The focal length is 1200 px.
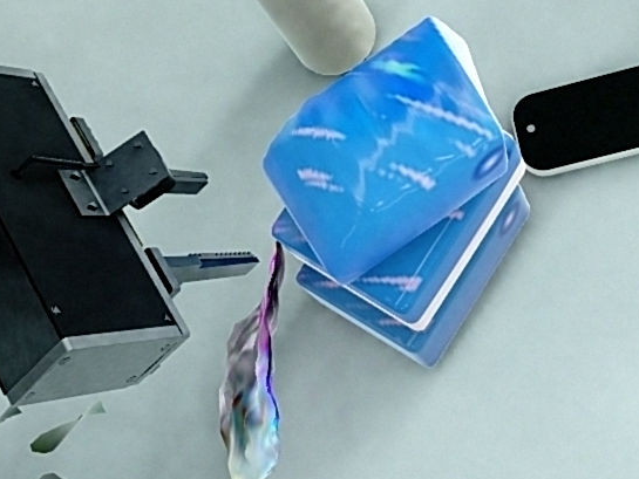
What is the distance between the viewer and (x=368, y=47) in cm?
87.7

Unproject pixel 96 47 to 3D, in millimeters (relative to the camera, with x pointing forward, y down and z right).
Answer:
(969, -156, -181)

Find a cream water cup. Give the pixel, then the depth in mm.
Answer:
(311, 27), 817 mm

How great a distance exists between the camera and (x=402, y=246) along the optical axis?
0.714 meters

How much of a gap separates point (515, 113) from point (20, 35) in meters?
0.431

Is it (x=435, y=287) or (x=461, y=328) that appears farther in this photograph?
(x=461, y=328)

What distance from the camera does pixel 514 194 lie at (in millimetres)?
762

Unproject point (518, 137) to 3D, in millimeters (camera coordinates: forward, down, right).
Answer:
(815, -70, 137)

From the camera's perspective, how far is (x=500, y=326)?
0.793 metres

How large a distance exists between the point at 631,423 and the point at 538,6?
1.002ft

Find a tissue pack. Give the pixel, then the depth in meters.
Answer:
(376, 190), 0.665 meters

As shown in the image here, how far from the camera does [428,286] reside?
71.2 centimetres

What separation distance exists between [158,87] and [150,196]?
0.384m

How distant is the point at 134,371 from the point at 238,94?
0.404 meters

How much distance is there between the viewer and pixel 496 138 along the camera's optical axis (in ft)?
2.177

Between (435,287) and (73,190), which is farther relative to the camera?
(435,287)

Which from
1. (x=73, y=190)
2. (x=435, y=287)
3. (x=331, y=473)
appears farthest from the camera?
(x=331, y=473)

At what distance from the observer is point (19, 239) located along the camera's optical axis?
0.505 m

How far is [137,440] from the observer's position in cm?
85.0
